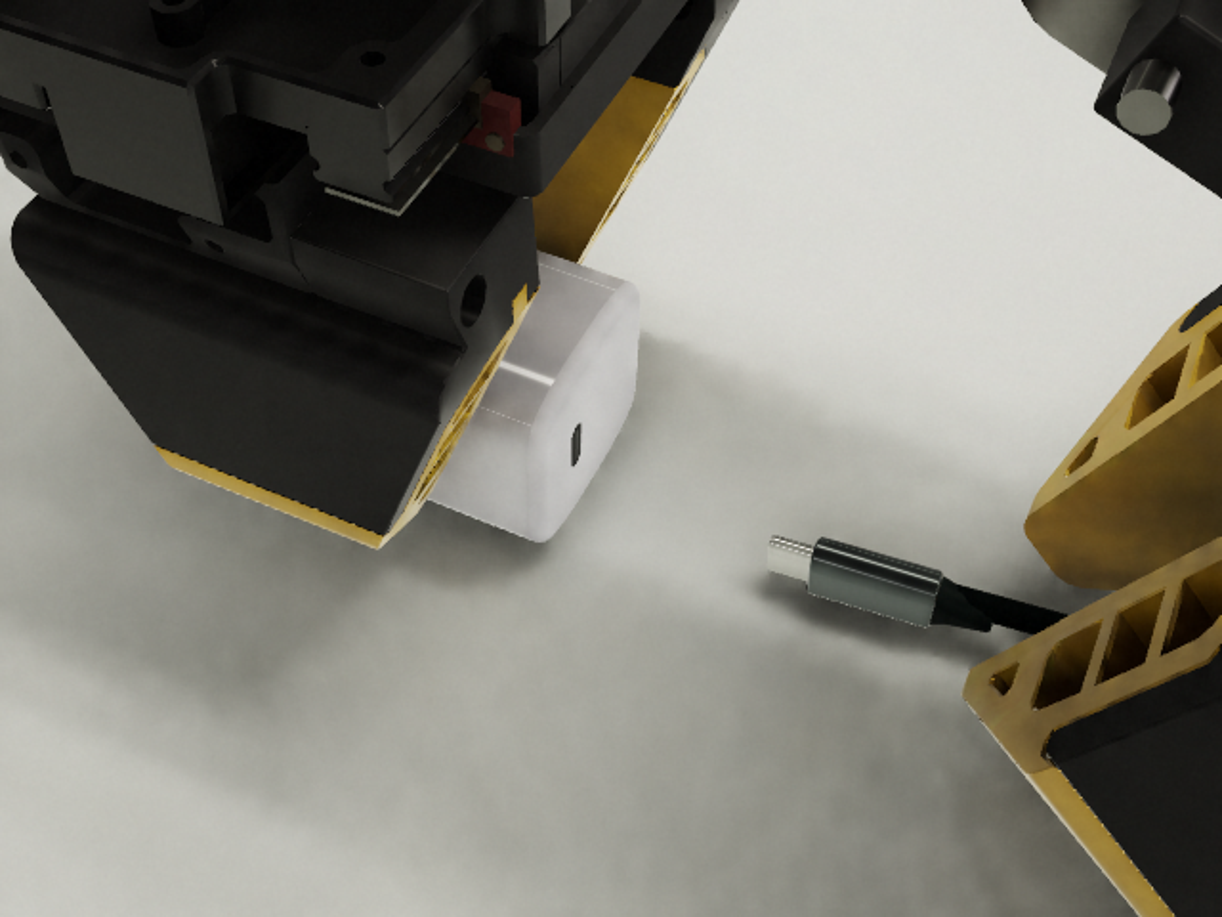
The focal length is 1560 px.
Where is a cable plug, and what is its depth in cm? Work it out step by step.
Pixel: (938, 598)
Opposite edges: (767, 551), (985, 613)
Size in pixels = √((985 - 767)² + (613 - 551)²) = 227 px
Real size ≈ 3.3 cm
Distance = focal length · real size / size in pixels = 1560 · 3.3 / 227 = 22.7 cm
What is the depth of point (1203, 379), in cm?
20.1
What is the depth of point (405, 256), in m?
0.169
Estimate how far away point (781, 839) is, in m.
0.213
